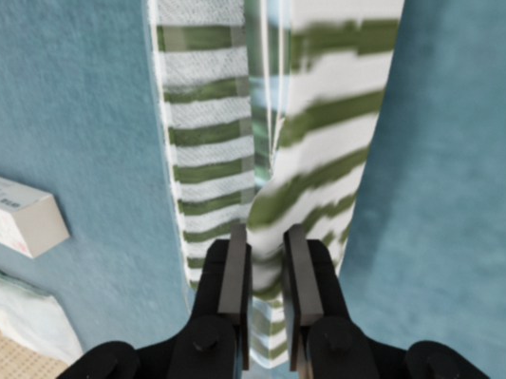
the floral toothpaste box seen at x=25, y=221 side-to-side offset from the fingertips (centimeters; use signs: + is right)	-24.5
